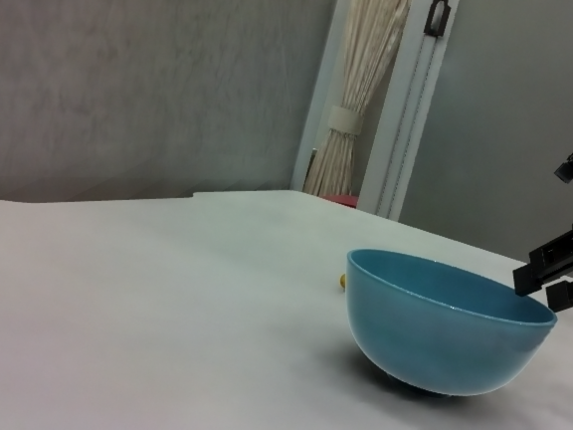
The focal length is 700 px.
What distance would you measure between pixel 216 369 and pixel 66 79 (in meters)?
0.461

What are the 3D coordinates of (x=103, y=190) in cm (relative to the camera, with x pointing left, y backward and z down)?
(22.5, -86.5, -3.0)

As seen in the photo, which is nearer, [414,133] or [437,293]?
[437,293]

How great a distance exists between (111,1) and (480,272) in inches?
24.72

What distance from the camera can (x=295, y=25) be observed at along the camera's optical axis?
48.04 inches

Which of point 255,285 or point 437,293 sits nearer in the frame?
point 437,293

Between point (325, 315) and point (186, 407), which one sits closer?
point (186, 407)

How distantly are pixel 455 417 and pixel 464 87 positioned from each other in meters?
1.681

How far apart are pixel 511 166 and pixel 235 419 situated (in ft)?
5.706

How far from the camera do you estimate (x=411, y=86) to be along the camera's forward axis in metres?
2.054

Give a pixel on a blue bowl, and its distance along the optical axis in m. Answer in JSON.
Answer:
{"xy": [457, 320], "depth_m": 0.409}

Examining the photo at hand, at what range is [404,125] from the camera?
6.769 feet

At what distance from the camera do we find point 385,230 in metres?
1.190

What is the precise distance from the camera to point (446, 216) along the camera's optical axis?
203.3 centimetres

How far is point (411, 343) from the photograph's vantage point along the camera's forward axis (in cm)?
42.5

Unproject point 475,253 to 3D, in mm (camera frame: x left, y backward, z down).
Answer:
(-328, -1201, 67)

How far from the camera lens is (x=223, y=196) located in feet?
3.575

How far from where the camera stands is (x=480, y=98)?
197.9 cm
